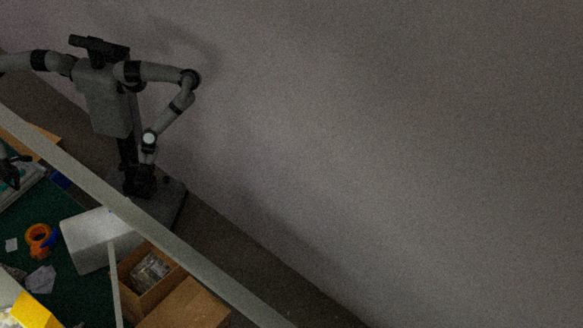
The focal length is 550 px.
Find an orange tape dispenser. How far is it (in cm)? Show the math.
Pixel: (39, 251)
Endpoints: (32, 258), (46, 224)
Size in the image = sqrt((46 - 32)^2 + (258 - 224)^2) = 37 px
Physical size: about 14.6 cm
Distance = focal length * physical size / size in the image = 550 * 14.6 / 37 = 217.0 cm
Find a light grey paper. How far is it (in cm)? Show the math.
Pixel: (42, 280)
Endpoints: (24, 279), (54, 279)
Size in the image = 54 - 24 = 30 px
Physical size: about 11.8 cm
Distance = focal length * physical size / size in the image = 550 * 11.8 / 30 = 216.3 cm
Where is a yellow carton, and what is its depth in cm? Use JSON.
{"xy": [33, 309], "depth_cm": 143.5}
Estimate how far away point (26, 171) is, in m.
2.510
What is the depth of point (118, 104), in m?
2.371
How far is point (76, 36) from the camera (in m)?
2.150
